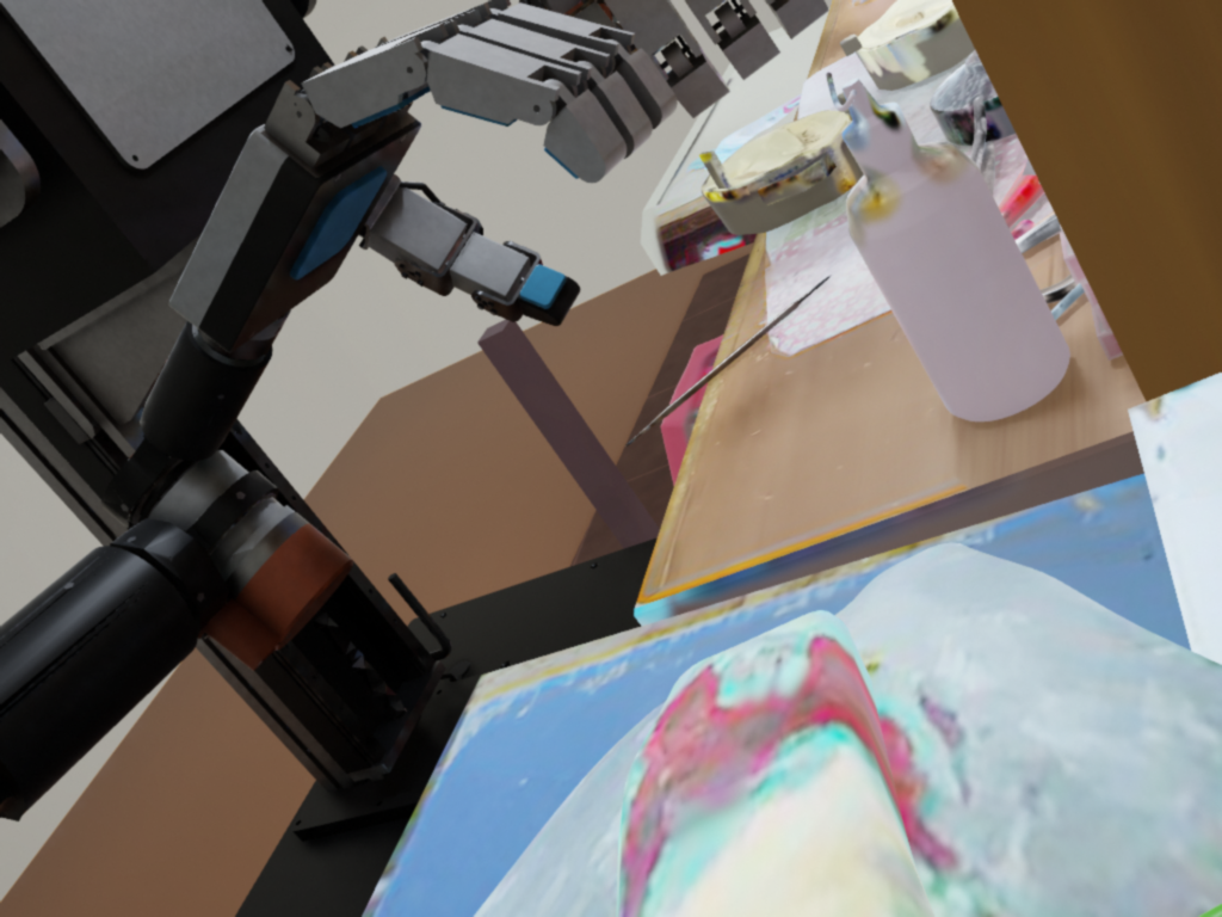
### To pick up the plastic liquid bottle located at (960, 313), how wide is it across? (Unit: mm)
~47 millimeters.

### what is distance of the yellow plaster dental mold located at (769, 180) to the camera
(Unit: mm)
~756 millimeters.

### Estimate the true distance between the plastic liquid bottle located at (960, 313) and the yellow plaster dental mold located at (769, 180). (Unit: mm)
~327 millimeters.

### What does the plastic liquid bottle located at (960, 313) measure lengthwise? (Unit: mm)
~96 millimeters.

